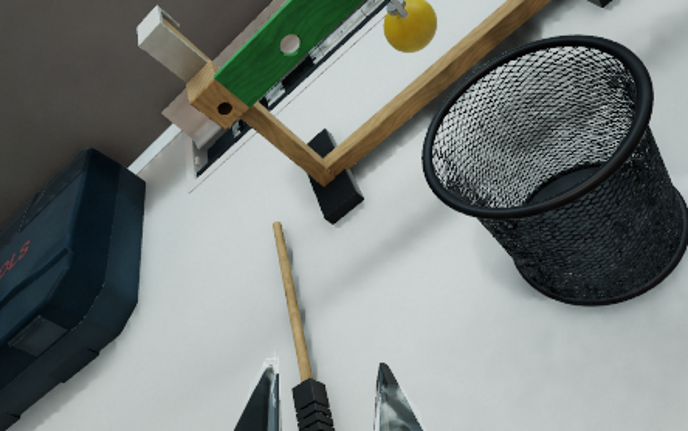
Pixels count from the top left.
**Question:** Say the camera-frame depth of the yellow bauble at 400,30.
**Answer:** The yellow bauble at 400,30 has a depth from the camera of 310 mm.

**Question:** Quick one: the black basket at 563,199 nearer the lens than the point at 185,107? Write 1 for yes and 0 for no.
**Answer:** 1

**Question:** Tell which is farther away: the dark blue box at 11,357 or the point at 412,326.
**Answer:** Looking at the dark blue box at 11,357 and the point at 412,326, the one further back is the dark blue box at 11,357.

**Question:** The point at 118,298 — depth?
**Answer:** From the viewpoint of this photo, the point at 118,298 is 520 mm away.

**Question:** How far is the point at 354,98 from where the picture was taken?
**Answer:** By my estimate, the point at 354,98 is 477 mm from the camera.

